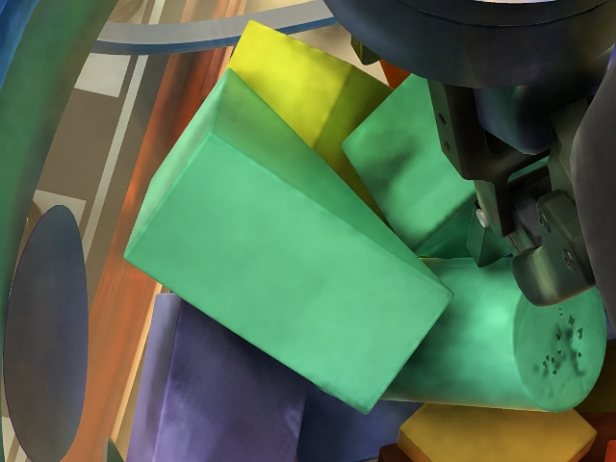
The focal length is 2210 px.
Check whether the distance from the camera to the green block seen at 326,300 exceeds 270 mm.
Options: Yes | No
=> Yes
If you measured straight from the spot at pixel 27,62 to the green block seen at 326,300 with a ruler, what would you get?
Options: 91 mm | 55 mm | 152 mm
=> 91 mm
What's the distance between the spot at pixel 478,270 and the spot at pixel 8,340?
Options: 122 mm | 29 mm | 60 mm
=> 122 mm
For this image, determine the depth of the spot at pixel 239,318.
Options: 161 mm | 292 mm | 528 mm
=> 528 mm
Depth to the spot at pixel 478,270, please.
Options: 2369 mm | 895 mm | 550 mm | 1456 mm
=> 550 mm
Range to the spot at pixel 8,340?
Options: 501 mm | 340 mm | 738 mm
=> 501 mm
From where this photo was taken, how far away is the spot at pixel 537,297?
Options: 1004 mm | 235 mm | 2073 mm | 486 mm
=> 486 mm
